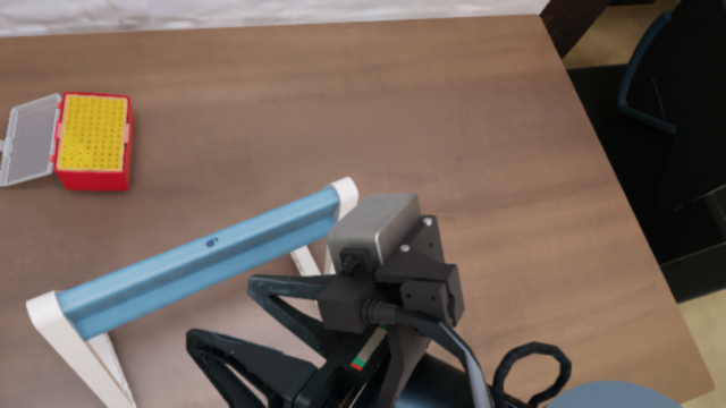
Point (221, 187) has a depth from the camera of 779 millimeters.
The z-distance from the camera to point (511, 353) is 205 millimeters.
Given point (229, 298) and point (508, 116), the farther one from the lens is point (508, 116).
The camera's distance to point (287, 152) is greater than its distance to point (62, 314) by 416 millimeters.
Seen from the camera, point (127, 354) lies at a depth of 660 millimeters.
